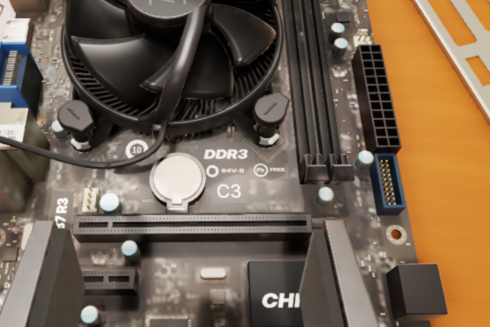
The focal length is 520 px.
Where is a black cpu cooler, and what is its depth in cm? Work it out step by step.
Location: (109, 35)
Edges: (61, 52), (282, 46)
Apparent size = sqrt((282 - 61)^2 + (52 - 46)^2) = 221 px
Real size ≈ 8.9 cm
Depth = focal length * real size / apparent size = 520 * 8.9 / 221 = 20.9 cm
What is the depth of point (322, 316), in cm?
9.7
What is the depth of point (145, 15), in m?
0.183
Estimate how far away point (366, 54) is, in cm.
22.3
